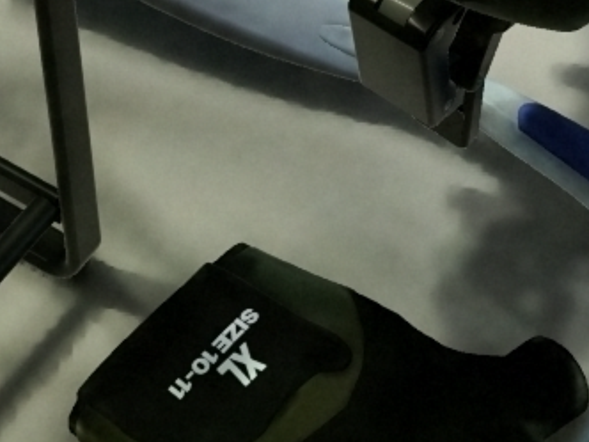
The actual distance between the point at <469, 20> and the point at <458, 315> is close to eleven centimetres.
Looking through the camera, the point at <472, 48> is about ninety-seven centimetres away.
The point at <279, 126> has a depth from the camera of one hundred seven centimetres.
